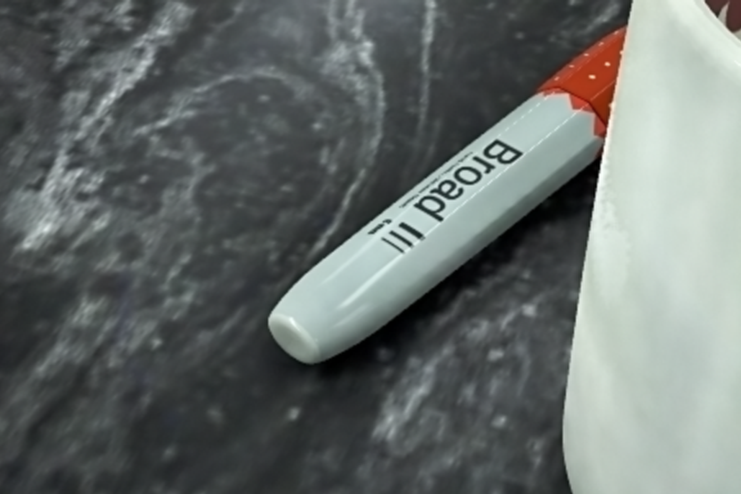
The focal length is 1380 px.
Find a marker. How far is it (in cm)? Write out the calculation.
Pixel: (419, 251)
Opposite edges: (409, 192), (464, 263)
Size in the image = √((464 − 409)² + (263 − 192)²) = 90 px
Physical size ≈ 1.9 cm
Distance from the camera = focal length × physical size ÷ size in the image = 1380 × 1.9 ÷ 90 = 29.1 cm
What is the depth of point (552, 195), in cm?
30.5
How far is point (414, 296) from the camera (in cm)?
27.4
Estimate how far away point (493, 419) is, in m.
0.261
